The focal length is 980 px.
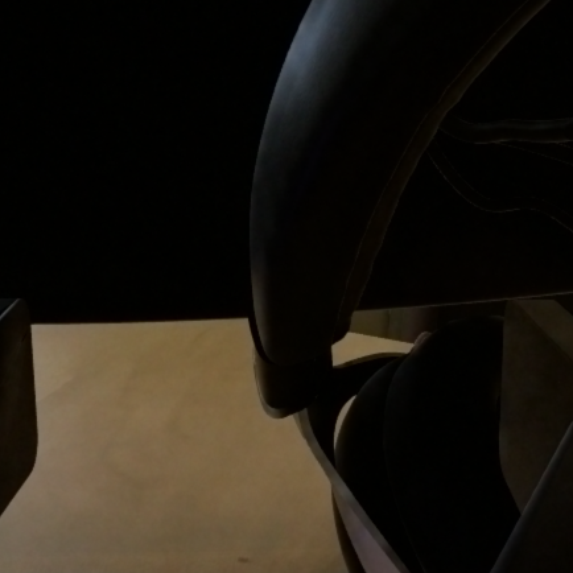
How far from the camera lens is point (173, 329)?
25.54 inches

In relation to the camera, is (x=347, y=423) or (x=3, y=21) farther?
(x=3, y=21)

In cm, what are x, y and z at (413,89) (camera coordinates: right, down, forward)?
(1.7, -2.7, 13.3)

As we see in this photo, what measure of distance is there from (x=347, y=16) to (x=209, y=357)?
0.488 m

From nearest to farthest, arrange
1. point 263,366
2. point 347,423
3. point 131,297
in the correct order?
point 263,366, point 347,423, point 131,297

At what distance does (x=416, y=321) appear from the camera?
161.9 cm

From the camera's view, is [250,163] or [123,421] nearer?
[250,163]

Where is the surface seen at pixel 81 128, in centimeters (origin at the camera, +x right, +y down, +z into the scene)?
(-6.6, -5.1, 31.7)

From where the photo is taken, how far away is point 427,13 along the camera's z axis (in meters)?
0.125

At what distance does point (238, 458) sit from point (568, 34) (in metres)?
0.282

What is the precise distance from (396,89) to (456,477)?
8.4 cm

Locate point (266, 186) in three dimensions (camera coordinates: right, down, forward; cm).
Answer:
(-0.3, -1.6, 15.6)

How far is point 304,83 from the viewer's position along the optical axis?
145mm

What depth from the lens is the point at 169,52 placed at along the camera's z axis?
1.000 ft

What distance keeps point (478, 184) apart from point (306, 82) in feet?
0.722

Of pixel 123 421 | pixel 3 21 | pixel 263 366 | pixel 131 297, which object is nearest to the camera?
pixel 263 366

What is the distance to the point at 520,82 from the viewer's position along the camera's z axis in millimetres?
331

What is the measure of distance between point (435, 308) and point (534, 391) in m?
1.743

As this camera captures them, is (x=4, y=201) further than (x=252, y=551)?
No

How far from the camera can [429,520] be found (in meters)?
0.186

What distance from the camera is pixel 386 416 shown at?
20.8cm

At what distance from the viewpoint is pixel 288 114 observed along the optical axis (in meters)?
0.149

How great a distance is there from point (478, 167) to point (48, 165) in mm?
149
